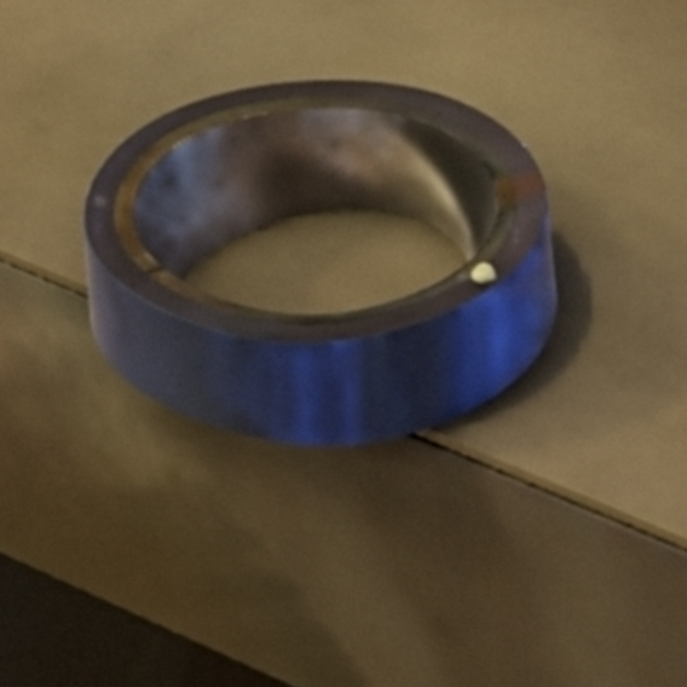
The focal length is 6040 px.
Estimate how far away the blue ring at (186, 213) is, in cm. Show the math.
True span ≈ 9.4 cm
Edge pixels: (87, 282), (550, 244)
Span in pixels = √((550 − 87)² + (282 − 244)²) = 465 px
Distance = focal length × true span / span in pixels = 6040 × 9.4 / 465 = 122.1 cm
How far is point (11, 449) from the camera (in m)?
1.299
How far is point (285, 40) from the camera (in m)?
1.334
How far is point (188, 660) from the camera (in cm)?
167.7
